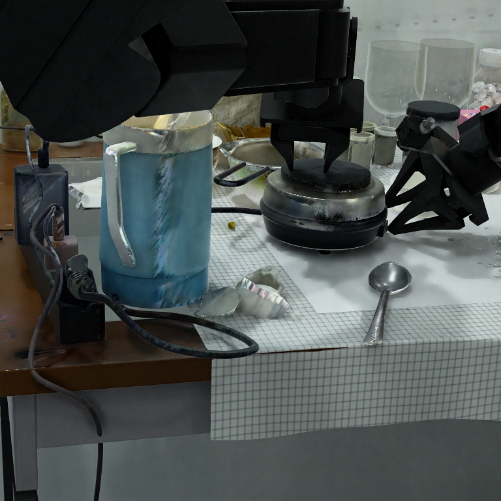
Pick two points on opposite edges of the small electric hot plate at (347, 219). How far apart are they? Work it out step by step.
Physical size ≈ 13.6 cm
Edges: (259, 206), (386, 206)
Size in pixels = 386 - 259 = 127 px
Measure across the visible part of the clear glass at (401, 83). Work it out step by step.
Physical size ≈ 8.5 cm
Edges: (364, 80), (425, 86)
Size in pixels = sqrt((425 - 364)^2 + (86 - 80)^2) = 61 px
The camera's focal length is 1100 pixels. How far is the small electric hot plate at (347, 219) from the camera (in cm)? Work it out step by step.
Depth = focal length * physical size / size in pixels = 1100 * 13.6 / 127 = 117.8 cm
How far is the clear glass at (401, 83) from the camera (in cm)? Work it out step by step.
Depth = focal length * physical size / size in pixels = 1100 * 8.5 / 61 = 153.3 cm
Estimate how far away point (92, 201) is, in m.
1.278
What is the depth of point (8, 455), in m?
1.508
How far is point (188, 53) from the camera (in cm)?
81.9
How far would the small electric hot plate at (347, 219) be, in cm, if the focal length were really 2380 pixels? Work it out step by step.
Depth = focal length * physical size / size in pixels = 2380 * 13.6 / 127 = 254.9 cm
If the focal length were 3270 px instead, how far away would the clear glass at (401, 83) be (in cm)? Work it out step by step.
Depth = focal length * physical size / size in pixels = 3270 * 8.5 / 61 = 455.7 cm
